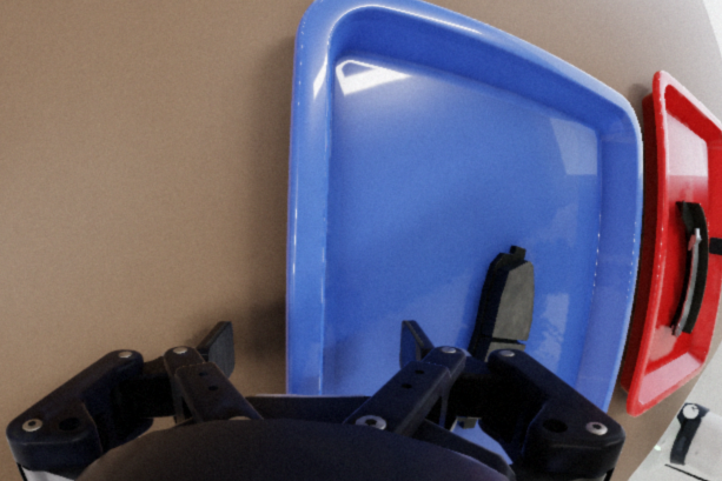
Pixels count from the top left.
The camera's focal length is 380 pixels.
Relative to where the hand is now, is the surface at 396,333 left or right?
right
How far does the TCP still need to travel forward to reach the level of the surface at 396,333?
22 mm
